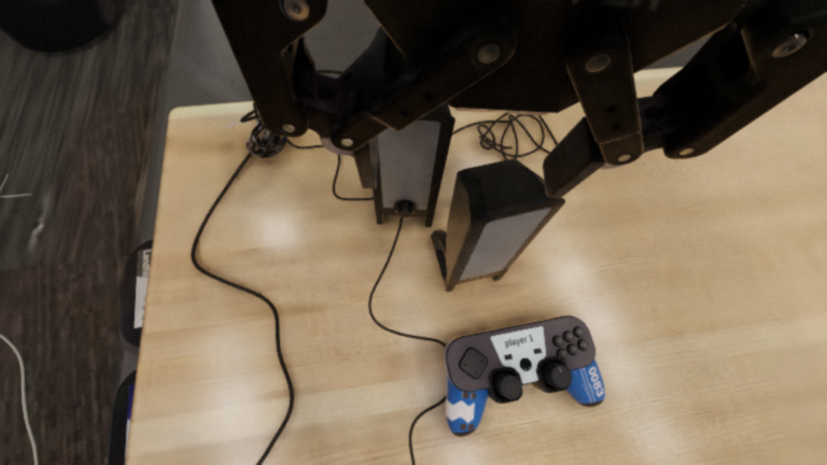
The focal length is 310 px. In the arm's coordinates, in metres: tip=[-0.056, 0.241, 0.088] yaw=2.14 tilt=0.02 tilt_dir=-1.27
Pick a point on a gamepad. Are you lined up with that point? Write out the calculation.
Gamepad: pixel (549, 348)
Spot straight below the gripper: (428, 263)
Offset right in the image ≈ 0.109 m
Offset up in the image ≈ -0.085 m
Image right, in the arm's axes = (cos(yaw), sin(yaw)) = (cos(2.14), sin(2.14)) = (-0.539, 0.842)
Image up, in the arm's axes = (-sin(yaw), cos(yaw)) = (-0.842, -0.539)
Move = offset right × image right + offset up × image up = 0.109 × (-0.539, 0.842) + (-0.085) × (-0.842, -0.539) = (0.013, 0.138) m
Target = tip + move = (-0.056, 0.241) + (0.013, 0.138) = (-0.043, 0.379) m
Length of the move = √(0.013² + 0.138²) = 0.139 m
Lined up (within 0.02 m)? 0.139 ≥ 0.02, so no
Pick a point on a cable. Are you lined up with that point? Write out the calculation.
Cable: pixel (484, 139)
Spot straight below the gripper: (428, 263)
Offset right in the image ≈ 0.067 m
Offset up in the image ≈ 0.155 m
Image right, in the arm's axes = (cos(yaw), sin(yaw)) = (cos(2.14), sin(2.14)) = (-0.539, 0.842)
Image up, in the arm's axes = (-sin(yaw), cos(yaw)) = (-0.842, -0.539)
Move = offset right × image right + offset up × image up = 0.067 × (-0.539, 0.842) + 0.155 × (-0.842, -0.539) = (-0.167, -0.027) m
Target = tip + move = (-0.056, 0.241) + (-0.167, -0.027) = (-0.223, 0.214) m
Length of the move = √((-0.167)² + (-0.027)²) = 0.169 m
Lined up (within 0.02 m)? 0.169 ≥ 0.02, so no
